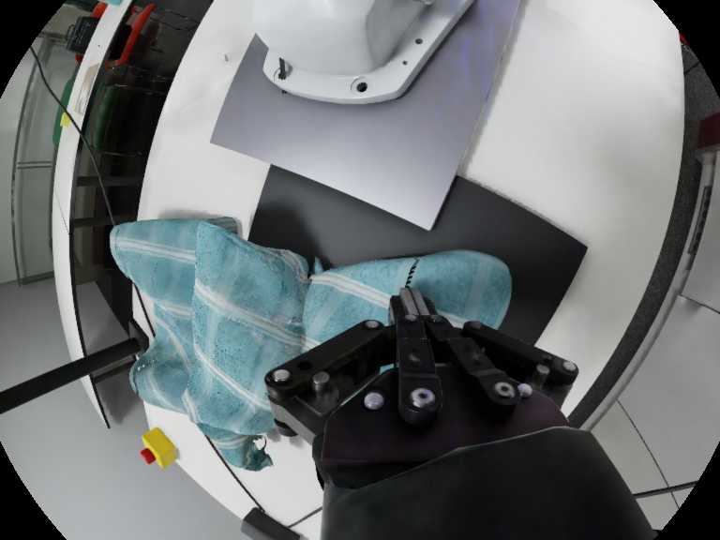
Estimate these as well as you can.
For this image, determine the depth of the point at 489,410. approximately 66 mm
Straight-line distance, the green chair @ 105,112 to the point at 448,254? approximately 1996 mm
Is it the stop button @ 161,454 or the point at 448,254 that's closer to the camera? the point at 448,254
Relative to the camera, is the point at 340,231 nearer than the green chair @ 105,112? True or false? true
